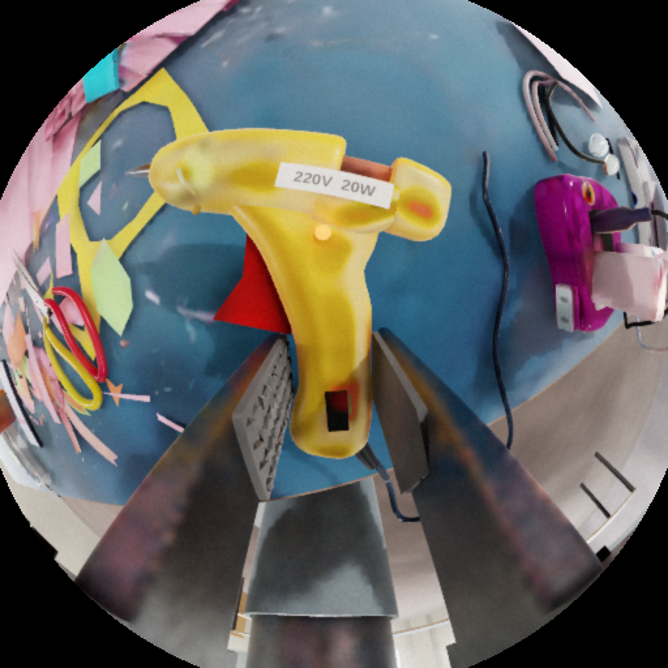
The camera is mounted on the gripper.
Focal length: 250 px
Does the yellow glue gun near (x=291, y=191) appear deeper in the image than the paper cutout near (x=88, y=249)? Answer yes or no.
no
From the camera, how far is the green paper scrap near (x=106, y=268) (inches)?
4.3 inches
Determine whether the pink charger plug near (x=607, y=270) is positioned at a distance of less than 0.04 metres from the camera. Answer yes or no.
no
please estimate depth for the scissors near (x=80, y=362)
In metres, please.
0.120 metres
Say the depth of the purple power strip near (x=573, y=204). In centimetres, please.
7.7 centimetres
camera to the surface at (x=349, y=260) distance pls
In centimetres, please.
6.6 centimetres
